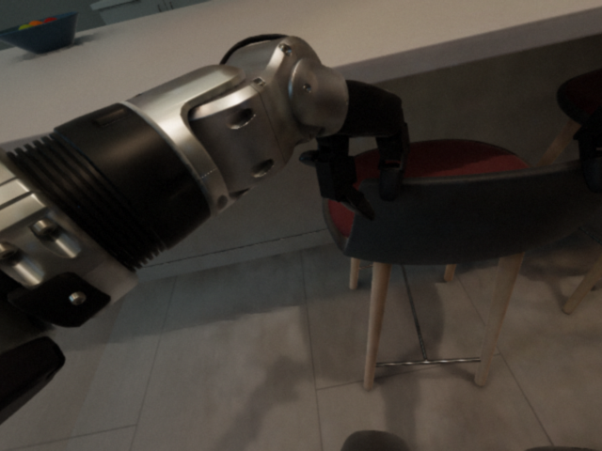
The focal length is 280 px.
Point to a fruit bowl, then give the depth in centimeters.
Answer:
(36,35), 89.4 centimeters

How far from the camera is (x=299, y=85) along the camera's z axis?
0.146 meters

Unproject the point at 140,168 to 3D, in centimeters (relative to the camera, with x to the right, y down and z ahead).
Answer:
(-5.4, -1.9, 9.9)

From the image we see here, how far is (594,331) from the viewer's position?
2.650ft

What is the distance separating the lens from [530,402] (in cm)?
73.6

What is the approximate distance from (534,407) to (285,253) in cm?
100.0

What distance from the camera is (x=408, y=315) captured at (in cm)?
97.8

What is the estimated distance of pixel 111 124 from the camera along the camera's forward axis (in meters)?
0.100

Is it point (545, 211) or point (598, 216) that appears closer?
point (545, 211)

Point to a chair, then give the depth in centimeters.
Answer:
[444,185], 27.2 centimeters

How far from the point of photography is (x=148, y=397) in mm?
1000

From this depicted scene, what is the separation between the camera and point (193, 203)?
114 millimetres

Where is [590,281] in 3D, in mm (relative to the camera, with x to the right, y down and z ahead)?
(859, 166, 757)

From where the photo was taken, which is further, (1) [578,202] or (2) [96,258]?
(1) [578,202]

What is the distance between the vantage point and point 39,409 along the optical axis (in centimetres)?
106.5

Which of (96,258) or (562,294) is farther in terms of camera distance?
(562,294)

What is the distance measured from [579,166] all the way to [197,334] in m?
1.206

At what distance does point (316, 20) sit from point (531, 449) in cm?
82.1

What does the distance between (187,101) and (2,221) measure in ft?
0.222
